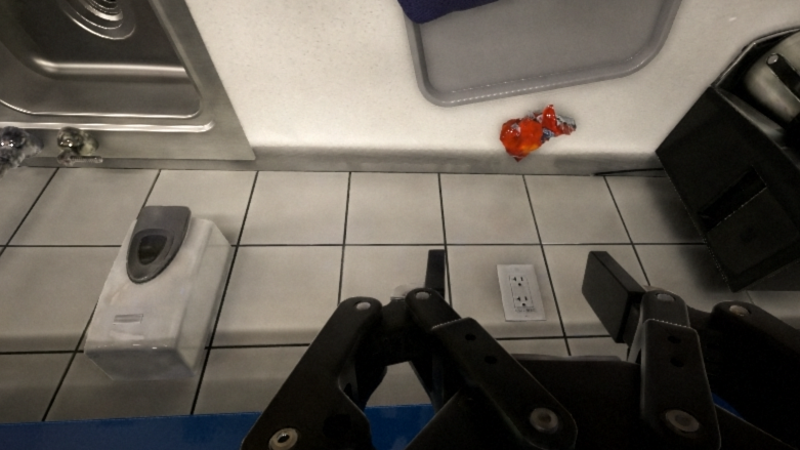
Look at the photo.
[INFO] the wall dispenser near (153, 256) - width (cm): 8.0
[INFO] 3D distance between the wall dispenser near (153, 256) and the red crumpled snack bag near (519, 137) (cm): 67.3
